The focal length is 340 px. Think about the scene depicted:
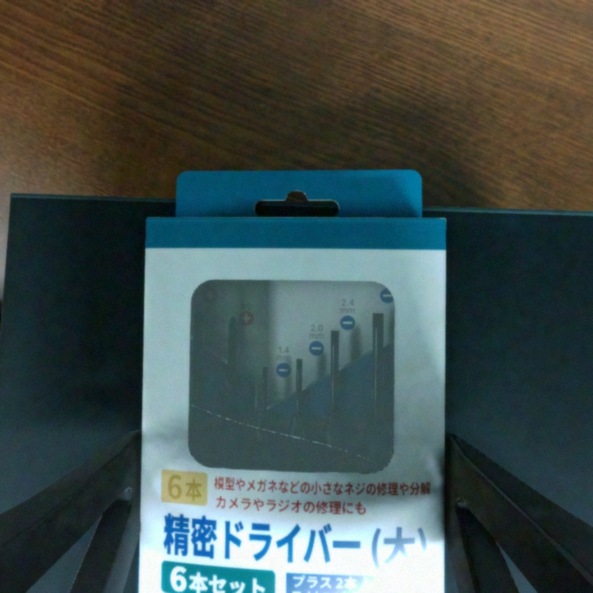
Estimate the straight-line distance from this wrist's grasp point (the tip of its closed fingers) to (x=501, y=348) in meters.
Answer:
0.068

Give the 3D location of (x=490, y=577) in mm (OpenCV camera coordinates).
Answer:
(40, 57, 70)

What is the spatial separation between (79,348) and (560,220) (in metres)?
0.153

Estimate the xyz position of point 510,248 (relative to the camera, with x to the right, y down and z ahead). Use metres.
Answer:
(0.064, -0.014, 0.103)

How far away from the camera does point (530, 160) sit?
0.181 metres

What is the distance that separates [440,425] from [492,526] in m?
0.023

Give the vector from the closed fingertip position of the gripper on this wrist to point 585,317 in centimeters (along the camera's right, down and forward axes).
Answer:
(8.6, -3.6, 0.8)

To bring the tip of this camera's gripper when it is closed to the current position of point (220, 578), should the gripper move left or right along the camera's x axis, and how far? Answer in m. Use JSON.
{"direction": "left", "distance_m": 0.017}

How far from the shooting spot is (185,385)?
85mm

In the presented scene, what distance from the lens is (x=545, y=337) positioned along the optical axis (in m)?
0.101

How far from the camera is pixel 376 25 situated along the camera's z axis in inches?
7.28

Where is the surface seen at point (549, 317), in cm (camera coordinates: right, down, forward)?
(7.5, 0.6, 10.1)

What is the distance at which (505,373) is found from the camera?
10.2 cm

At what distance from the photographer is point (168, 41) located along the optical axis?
0.625ft

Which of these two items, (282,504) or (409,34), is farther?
(409,34)

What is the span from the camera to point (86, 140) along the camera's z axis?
0.193 m

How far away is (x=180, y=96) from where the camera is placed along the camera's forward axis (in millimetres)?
190

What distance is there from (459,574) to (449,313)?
6.3 centimetres

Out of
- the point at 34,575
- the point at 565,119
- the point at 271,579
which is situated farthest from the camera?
the point at 565,119

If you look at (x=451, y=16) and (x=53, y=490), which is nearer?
(x=53, y=490)

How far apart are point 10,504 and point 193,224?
0.107m

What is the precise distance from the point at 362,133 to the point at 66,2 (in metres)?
0.183

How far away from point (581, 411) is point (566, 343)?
0.066 ft

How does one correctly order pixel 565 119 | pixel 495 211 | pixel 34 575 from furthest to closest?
pixel 565 119 > pixel 495 211 > pixel 34 575

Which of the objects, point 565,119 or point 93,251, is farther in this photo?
point 565,119

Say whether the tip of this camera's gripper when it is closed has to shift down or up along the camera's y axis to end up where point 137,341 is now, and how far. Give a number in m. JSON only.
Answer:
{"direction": "up", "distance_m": 0.028}

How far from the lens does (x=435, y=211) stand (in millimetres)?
104
